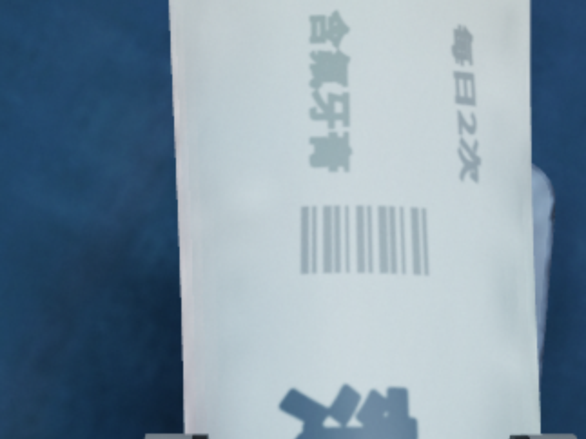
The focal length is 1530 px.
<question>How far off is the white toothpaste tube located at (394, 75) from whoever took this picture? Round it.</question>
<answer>19 cm.</answer>
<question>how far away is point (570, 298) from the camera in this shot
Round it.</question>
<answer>29 cm.</answer>
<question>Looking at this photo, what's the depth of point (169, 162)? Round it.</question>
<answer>30 cm.</answer>
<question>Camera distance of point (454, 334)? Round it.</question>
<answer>17 cm.</answer>
